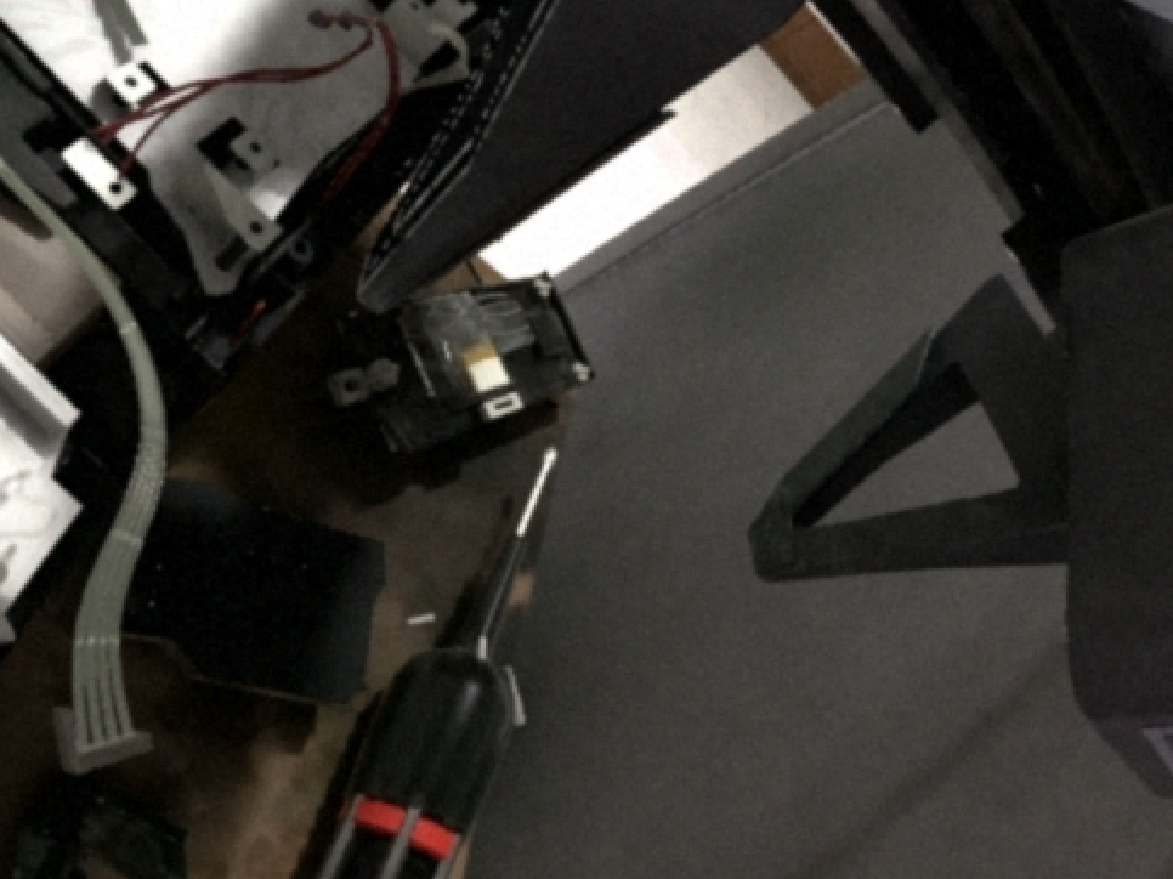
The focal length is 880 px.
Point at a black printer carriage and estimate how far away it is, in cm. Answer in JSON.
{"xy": [530, 355], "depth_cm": 35.9}
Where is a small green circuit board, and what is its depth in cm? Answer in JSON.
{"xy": [129, 855], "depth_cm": 19.6}
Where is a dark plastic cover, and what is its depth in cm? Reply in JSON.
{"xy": [282, 576], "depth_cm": 25.2}
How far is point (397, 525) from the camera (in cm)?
30.9
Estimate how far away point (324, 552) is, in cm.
26.2
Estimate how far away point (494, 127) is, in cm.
9.4
